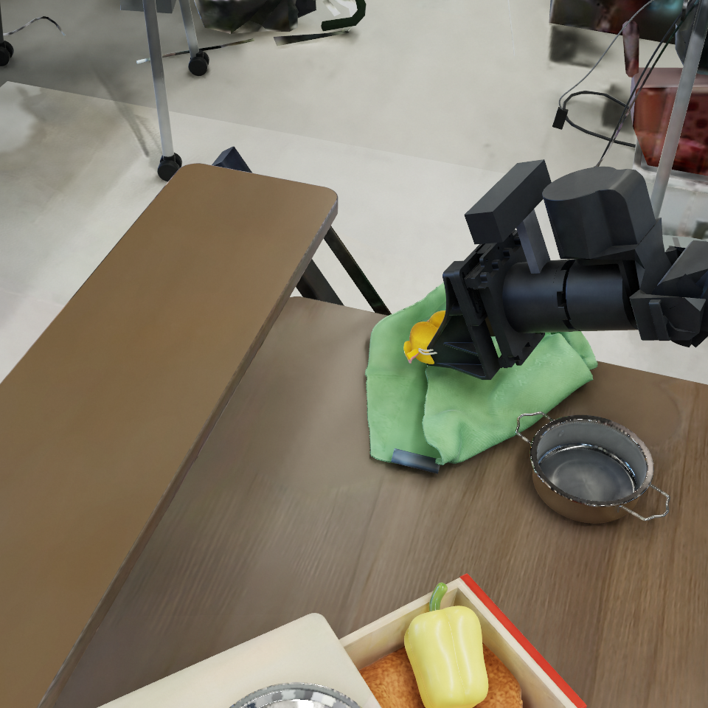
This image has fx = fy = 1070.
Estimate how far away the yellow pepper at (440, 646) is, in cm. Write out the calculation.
Physical size ≈ 4.7 cm
Opposite edges: (406, 651), (482, 641)
Size in the image = sqrt((482 - 406)^2 + (651 - 641)^2) = 77 px
Depth = focal length * physical size / size in the image = 1070 * 4.7 / 77 = 65.3 cm
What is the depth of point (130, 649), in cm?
73.5
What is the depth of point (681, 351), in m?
2.140
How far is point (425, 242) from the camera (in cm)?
235.5
